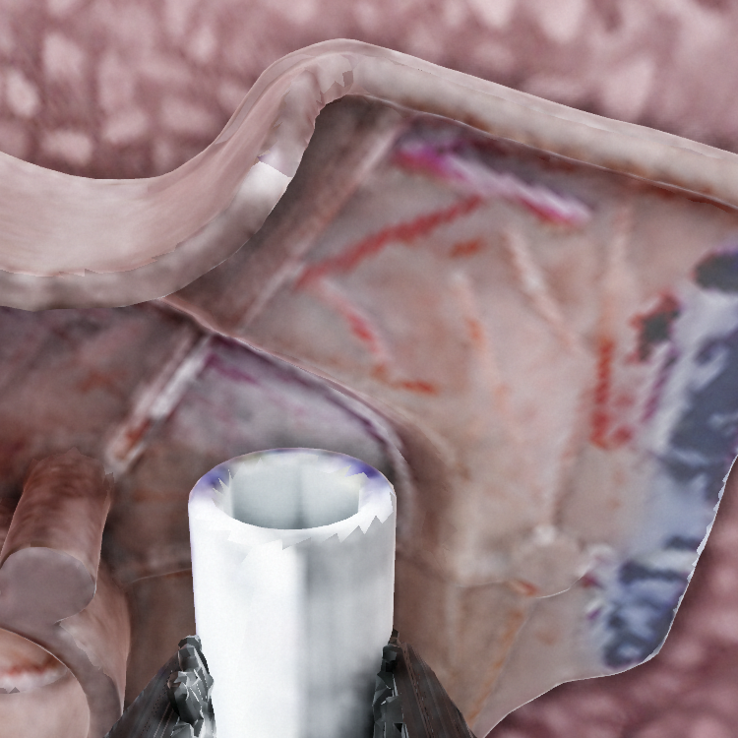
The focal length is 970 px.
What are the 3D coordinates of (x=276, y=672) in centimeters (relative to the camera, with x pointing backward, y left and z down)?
(-8.7, 0.8, 2.7)

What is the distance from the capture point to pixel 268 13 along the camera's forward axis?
10.7 centimetres

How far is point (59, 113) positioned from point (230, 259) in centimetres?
4.1

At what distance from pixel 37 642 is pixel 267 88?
62 millimetres

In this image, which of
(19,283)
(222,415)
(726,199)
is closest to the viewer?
(19,283)

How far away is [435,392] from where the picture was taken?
0.326 feet

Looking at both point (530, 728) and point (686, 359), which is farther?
point (530, 728)

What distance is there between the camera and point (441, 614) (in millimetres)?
115

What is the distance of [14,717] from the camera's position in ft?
0.400

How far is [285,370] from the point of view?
0.110 meters

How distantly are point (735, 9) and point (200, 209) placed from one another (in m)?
0.061

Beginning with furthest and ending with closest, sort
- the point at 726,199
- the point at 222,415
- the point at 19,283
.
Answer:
1. the point at 222,415
2. the point at 726,199
3. the point at 19,283

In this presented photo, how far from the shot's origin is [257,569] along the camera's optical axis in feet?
0.273

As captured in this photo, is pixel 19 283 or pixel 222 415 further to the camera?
pixel 222 415

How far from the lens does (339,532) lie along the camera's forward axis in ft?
0.275

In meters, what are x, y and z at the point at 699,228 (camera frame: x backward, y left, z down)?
(-0.091, -0.030, -0.013)

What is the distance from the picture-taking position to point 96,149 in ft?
0.379

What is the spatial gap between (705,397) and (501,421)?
0.021 meters

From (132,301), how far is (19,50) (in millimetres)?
64

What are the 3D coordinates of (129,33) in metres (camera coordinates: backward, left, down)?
(-0.110, 0.027, -0.038)

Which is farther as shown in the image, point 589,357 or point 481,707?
point 481,707

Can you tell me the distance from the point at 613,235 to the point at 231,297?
35 millimetres

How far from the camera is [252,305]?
9.0 centimetres
